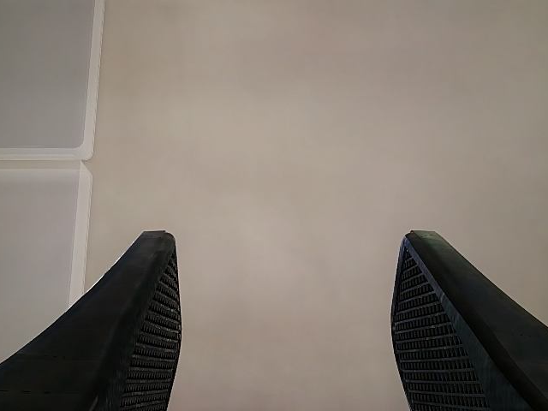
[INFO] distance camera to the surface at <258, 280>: 9.7 inches
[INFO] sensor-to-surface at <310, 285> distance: 9.7 inches
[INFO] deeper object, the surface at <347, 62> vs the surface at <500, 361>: the surface at <347, 62>
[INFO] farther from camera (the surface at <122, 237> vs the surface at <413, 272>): the surface at <122, 237>
